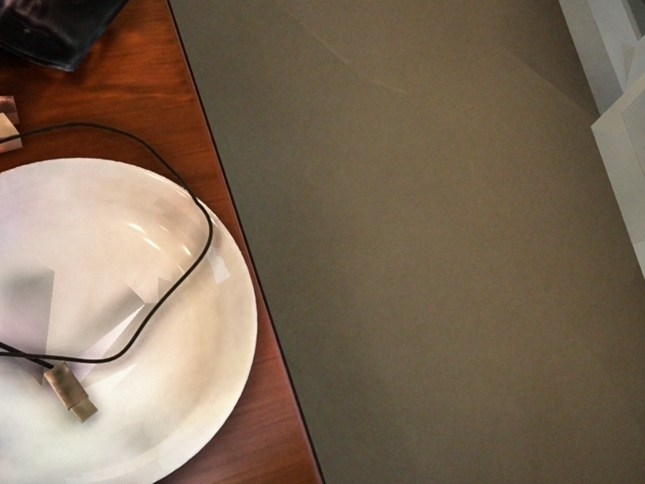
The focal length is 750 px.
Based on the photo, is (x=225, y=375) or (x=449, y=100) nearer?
(x=225, y=375)

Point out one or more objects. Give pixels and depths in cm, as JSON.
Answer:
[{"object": "usb cable", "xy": [73, 392], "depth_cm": 46.2}]

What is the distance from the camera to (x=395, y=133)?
1602 millimetres

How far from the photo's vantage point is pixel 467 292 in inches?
58.48

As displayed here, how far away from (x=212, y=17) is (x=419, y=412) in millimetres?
920

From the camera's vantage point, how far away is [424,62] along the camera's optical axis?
1.702 m

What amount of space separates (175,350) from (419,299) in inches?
39.26

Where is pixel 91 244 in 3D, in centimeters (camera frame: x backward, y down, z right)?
(-51.4, 0.2, -15.8)

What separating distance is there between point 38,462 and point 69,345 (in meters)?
0.076

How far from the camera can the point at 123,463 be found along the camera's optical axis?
45.0 cm

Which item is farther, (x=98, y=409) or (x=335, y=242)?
(x=335, y=242)

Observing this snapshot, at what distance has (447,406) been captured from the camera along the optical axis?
137.8cm

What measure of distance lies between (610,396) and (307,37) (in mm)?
971

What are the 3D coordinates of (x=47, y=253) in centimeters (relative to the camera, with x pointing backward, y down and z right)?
(-50.5, 0.7, -18.4)

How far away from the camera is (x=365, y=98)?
1.620 metres

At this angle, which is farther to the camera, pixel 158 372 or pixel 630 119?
pixel 630 119

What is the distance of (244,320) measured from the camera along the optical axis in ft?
1.617

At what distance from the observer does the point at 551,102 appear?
1.745 metres
